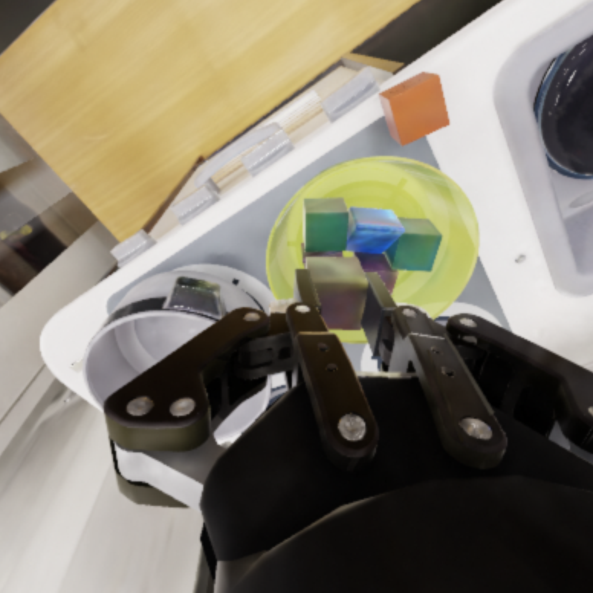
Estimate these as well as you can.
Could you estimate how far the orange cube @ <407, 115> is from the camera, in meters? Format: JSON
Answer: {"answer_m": 0.193}
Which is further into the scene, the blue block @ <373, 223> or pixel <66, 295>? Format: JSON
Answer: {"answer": "pixel <66, 295>"}
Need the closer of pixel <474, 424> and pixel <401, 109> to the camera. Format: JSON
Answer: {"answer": "pixel <474, 424>"}
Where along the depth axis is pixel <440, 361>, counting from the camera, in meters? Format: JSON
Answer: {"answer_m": 0.100}
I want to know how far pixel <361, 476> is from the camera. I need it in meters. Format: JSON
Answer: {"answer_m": 0.073}
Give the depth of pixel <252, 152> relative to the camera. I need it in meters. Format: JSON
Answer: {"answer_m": 0.276}
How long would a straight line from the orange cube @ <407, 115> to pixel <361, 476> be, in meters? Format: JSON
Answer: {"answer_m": 0.179}
